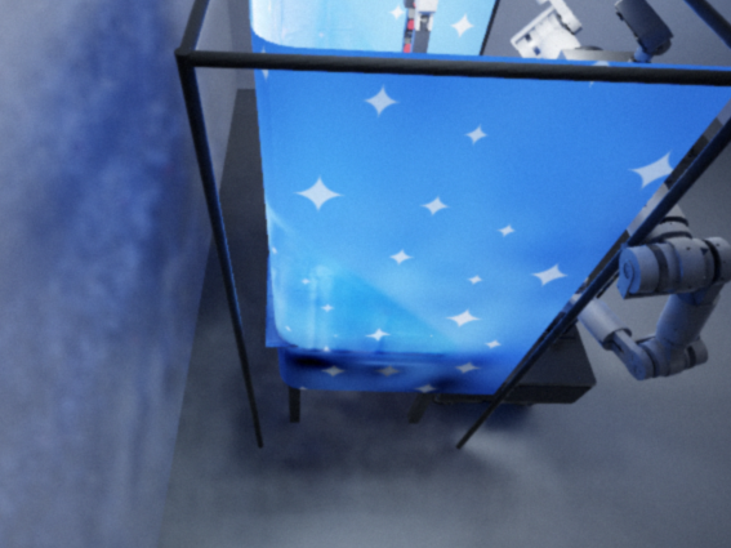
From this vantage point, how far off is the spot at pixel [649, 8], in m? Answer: 0.94 m
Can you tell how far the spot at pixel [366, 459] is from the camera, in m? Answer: 1.90 m
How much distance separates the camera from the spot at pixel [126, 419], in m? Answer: 1.32 m
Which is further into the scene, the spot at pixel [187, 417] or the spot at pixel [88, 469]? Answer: the spot at pixel [187, 417]
